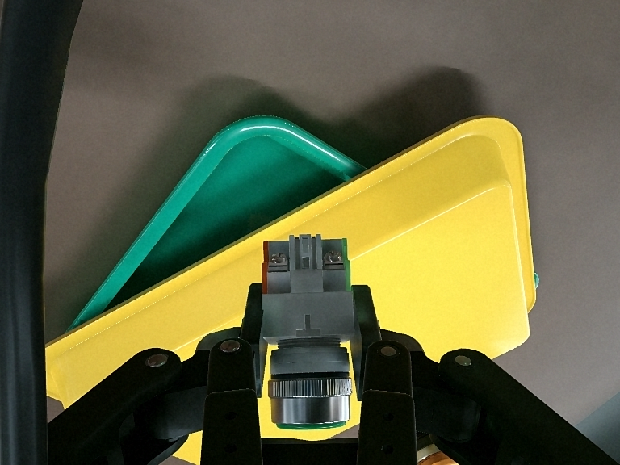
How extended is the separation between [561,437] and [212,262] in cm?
20.7

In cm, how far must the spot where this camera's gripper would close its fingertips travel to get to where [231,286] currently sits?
10.8

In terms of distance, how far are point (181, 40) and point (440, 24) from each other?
13.2 cm

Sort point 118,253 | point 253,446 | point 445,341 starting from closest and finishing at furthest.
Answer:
point 253,446 < point 118,253 < point 445,341

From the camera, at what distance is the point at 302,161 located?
28.7 centimetres

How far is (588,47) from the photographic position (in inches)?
11.59

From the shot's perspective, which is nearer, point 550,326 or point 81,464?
point 81,464

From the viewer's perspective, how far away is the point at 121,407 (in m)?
0.114

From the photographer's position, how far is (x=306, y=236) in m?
0.165

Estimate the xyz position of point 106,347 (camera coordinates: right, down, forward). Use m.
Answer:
(-0.120, 0.068, 0.288)

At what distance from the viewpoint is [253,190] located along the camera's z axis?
11.46 inches

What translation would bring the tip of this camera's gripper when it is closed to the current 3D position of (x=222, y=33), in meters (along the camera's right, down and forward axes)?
(-0.039, -0.118, 0.045)

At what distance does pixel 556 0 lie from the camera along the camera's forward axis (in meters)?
0.265

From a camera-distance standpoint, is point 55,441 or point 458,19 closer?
point 55,441

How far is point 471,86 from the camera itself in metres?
0.289

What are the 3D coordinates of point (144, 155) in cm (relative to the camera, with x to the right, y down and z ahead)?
(-8.7, -4.1, 25.7)

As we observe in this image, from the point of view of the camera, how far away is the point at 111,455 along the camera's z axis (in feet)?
0.369

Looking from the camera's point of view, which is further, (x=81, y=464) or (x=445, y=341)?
(x=445, y=341)

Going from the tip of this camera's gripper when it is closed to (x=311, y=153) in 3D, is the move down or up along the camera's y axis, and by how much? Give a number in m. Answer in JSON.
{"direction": "up", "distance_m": 0.068}

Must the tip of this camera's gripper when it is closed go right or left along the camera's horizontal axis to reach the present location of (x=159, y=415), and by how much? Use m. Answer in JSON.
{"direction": "left", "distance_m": 0.038}

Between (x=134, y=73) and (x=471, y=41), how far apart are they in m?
0.177

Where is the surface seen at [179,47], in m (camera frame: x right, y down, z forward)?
(-0.060, -0.085, 0.224)

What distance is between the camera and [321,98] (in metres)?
0.264

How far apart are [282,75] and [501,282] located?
201 millimetres

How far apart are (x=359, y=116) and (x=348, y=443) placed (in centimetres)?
20.7

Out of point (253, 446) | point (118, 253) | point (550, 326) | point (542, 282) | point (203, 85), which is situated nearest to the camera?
point (253, 446)

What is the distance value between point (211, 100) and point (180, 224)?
0.270 ft
